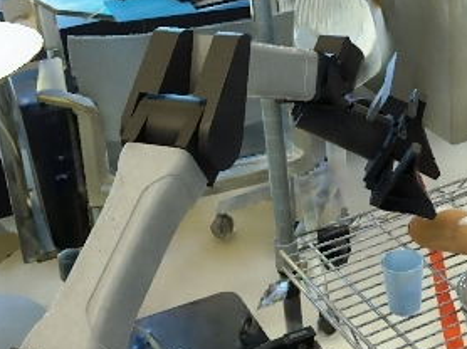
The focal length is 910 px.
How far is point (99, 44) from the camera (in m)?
1.892
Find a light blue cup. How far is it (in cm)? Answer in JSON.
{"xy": [402, 282], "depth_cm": 104.4}
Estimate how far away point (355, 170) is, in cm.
295.5
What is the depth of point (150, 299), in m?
2.377
